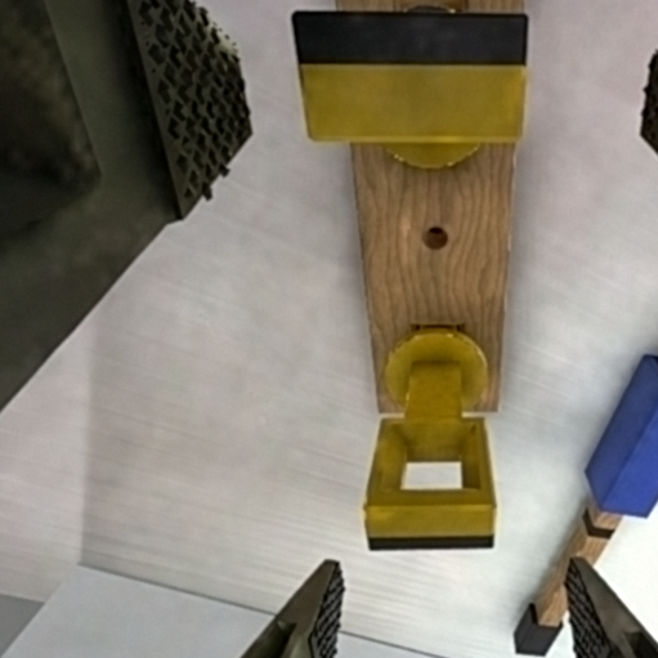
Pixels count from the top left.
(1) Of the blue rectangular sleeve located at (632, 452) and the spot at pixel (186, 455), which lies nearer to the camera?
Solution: The blue rectangular sleeve located at (632, 452).
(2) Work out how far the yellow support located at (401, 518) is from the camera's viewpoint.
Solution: 4.4 in.
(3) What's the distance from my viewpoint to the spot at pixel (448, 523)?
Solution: The spot at pixel (448, 523) sits about 4.3 in away.
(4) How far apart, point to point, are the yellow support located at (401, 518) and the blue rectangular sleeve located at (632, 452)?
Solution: ~6.4 in
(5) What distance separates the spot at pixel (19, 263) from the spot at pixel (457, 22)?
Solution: approx 2.4 in
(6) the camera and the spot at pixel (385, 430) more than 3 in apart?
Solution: Yes
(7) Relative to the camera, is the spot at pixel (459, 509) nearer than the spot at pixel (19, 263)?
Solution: No
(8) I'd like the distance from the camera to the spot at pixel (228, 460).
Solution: Approximately 12.0 in.
